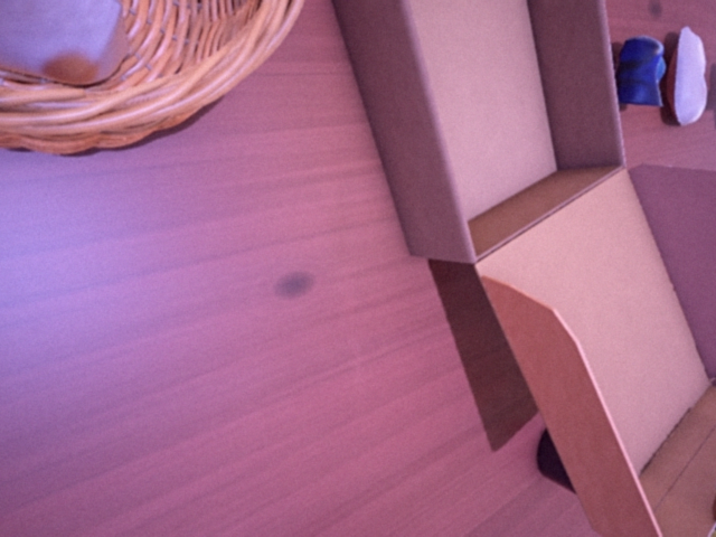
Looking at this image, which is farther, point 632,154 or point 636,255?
point 632,154

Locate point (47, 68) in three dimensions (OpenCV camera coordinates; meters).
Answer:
(-0.122, -0.079, 0.183)

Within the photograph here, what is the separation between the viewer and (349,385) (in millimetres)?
315

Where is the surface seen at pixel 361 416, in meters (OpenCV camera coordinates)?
(0.003, 0.104, 0.324)

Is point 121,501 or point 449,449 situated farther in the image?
point 449,449

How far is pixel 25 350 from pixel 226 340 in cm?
9.3

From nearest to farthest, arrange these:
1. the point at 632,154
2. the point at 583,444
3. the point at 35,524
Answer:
the point at 35,524
the point at 583,444
the point at 632,154

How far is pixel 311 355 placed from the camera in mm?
296

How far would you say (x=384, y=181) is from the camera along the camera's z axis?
314 mm

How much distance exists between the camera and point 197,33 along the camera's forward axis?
0.228 metres

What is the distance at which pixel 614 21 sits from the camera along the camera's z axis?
442 mm

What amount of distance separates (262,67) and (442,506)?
354mm

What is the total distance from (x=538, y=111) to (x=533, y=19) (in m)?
0.071

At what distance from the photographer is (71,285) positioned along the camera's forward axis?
22.1 cm

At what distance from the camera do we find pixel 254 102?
26.0cm

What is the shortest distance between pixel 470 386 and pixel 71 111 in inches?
13.43

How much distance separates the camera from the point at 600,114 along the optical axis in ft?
1.179
